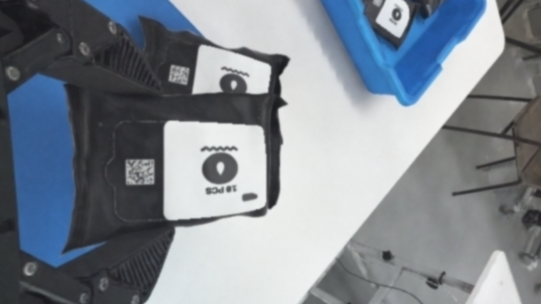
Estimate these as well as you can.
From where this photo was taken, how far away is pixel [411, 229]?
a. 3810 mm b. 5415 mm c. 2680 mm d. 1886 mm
d
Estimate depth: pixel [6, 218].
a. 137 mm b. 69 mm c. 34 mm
b
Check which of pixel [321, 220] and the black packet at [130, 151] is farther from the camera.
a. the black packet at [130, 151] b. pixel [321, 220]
b
